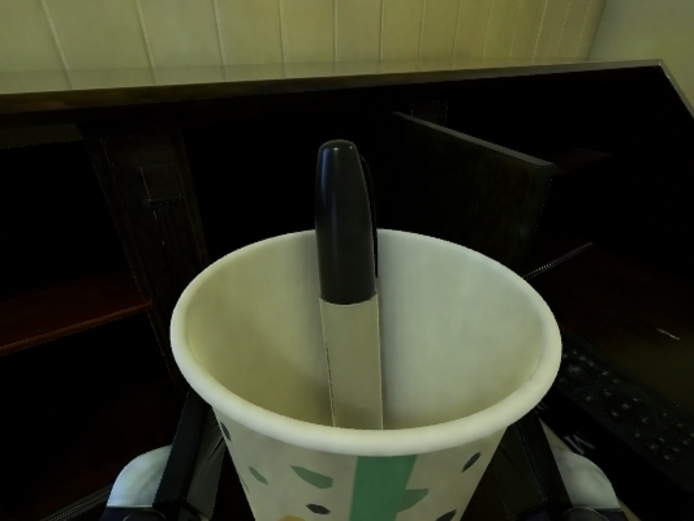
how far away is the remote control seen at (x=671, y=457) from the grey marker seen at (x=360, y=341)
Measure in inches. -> 9.3 in
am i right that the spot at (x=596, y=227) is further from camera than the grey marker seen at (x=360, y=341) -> Yes
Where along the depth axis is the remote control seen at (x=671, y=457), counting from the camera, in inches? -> 8.6 in
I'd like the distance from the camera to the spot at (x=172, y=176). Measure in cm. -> 19.4 cm
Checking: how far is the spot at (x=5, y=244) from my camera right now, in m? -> 0.277 m
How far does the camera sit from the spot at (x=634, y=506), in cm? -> 21.8 cm
